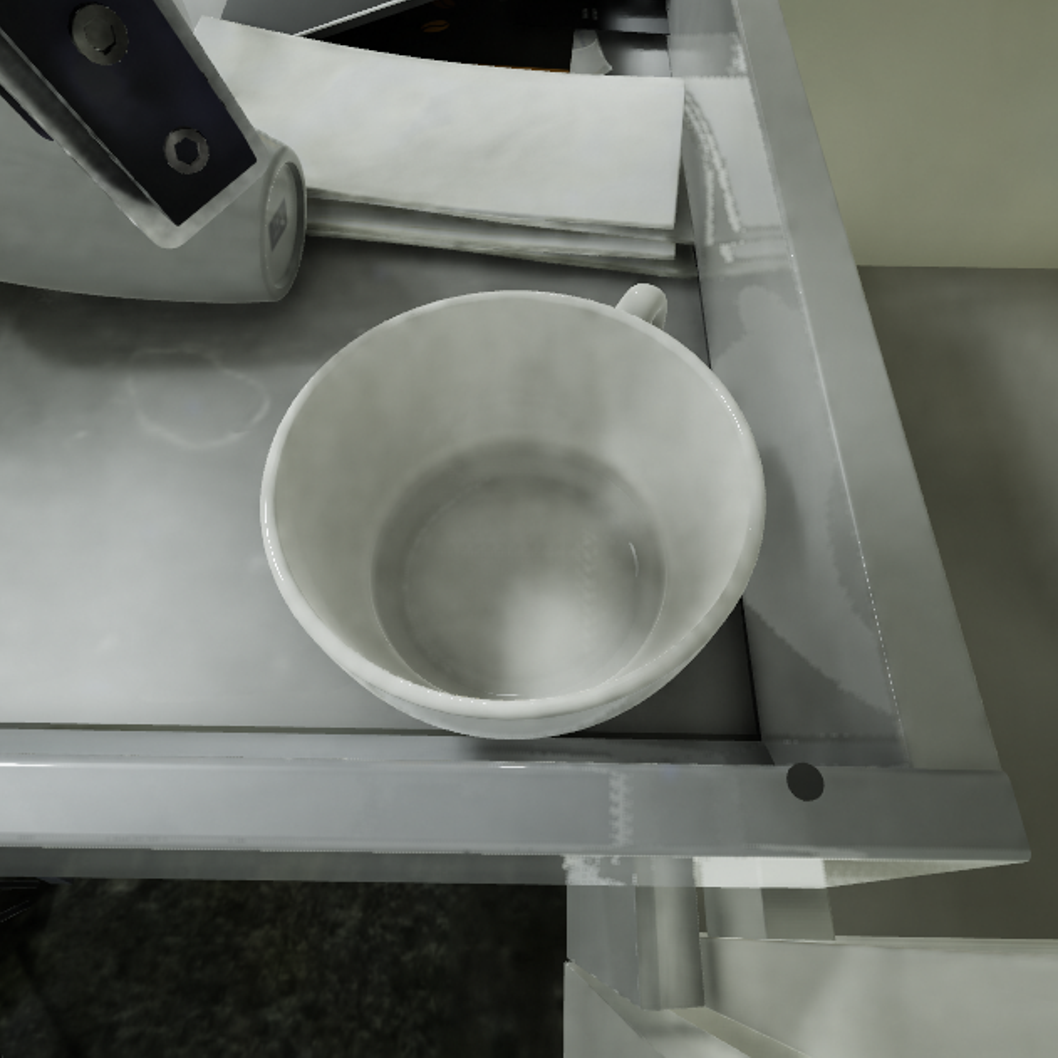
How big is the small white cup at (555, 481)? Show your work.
Actual size ≈ 9.7 cm
Endpoints: (316, 642), (715, 375)
Apparent size = √((715 - 316)² + (642 - 375)²) = 480 px
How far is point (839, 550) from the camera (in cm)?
12.9
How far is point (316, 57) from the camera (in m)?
0.288
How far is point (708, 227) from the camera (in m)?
0.237
